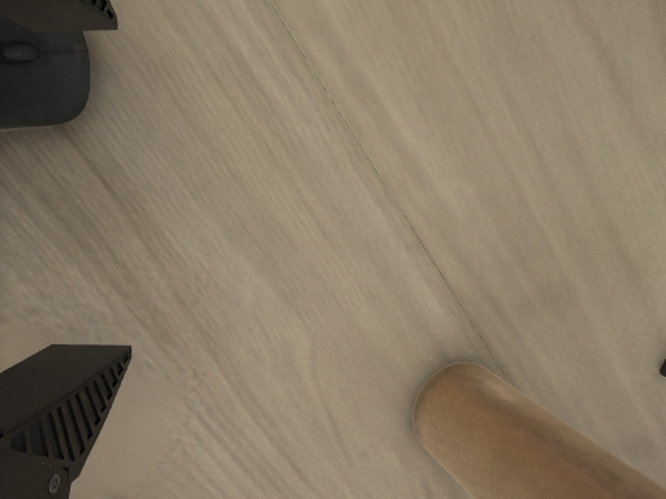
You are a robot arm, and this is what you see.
Q: From the camera, how far is the surface at (491, 308)?
A: ~358 mm.
Q: How far in front of the end effector tip, along its axis, is the surface at (357, 484)?
A: ~133 mm.
Q: The surface at (381, 204) left of the gripper?
A: No.
Q: is the surface at (357, 484) more right than the gripper fingers
A: Yes.
Q: If the gripper were to line up with the surface at (491, 308), would it shift left or right?
A: Right.
Q: Tell me whether the hand should shift up or down, as the wrist camera sees it, to point at the surface at (357, 484).
A: Down.
